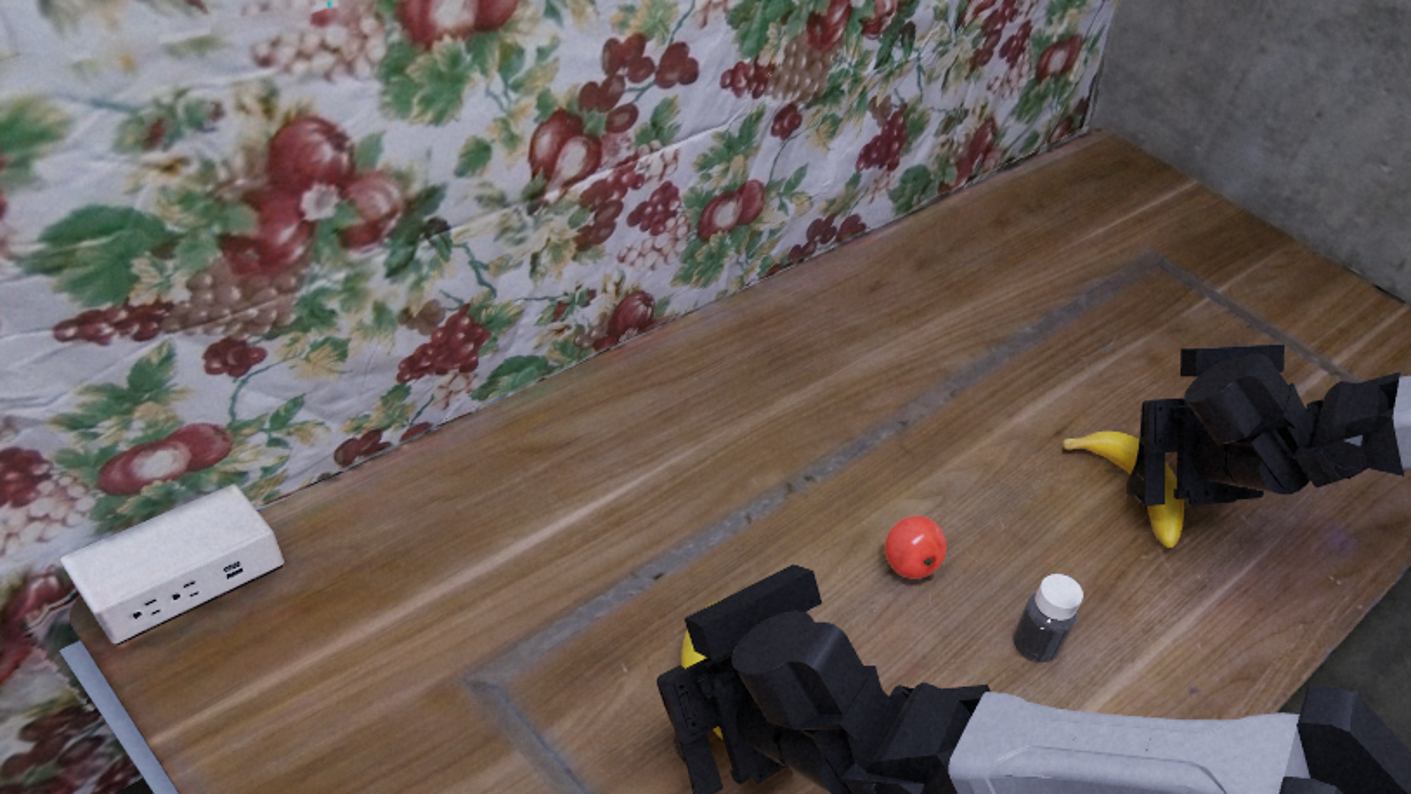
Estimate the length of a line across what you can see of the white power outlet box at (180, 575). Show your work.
Real size ≈ 8.2 cm
Endpoints: (153, 518), (195, 608)
Apparent size = √((195 − 153)² + (608 − 518)²) = 99 px
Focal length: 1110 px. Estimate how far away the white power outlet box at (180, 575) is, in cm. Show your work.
Distance = focal length × real size / apparent size = 1110 × 8.2 / 99 = 91.9 cm
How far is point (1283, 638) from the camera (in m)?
1.065
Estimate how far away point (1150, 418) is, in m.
1.044
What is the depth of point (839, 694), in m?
0.666
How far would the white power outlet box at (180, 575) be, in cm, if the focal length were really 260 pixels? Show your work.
Distance = focal length × real size / apparent size = 260 × 8.2 / 99 = 21.5 cm
